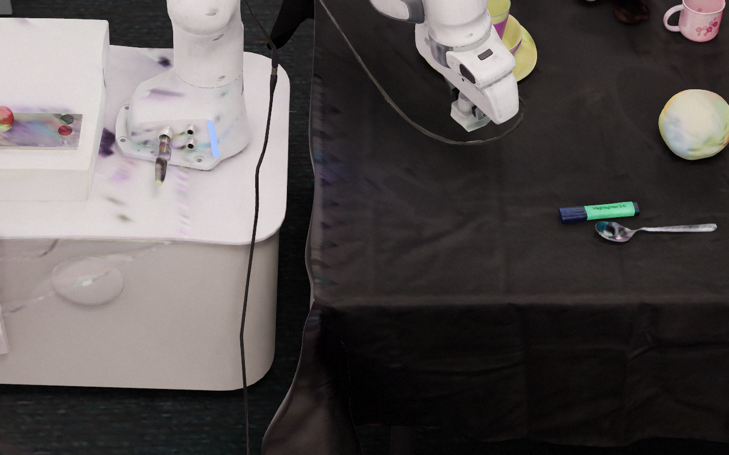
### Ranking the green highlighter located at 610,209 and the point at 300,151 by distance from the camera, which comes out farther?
the point at 300,151

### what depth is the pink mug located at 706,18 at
9.1 feet

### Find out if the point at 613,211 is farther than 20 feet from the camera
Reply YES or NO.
NO

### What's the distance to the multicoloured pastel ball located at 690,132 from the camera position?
8.3 feet

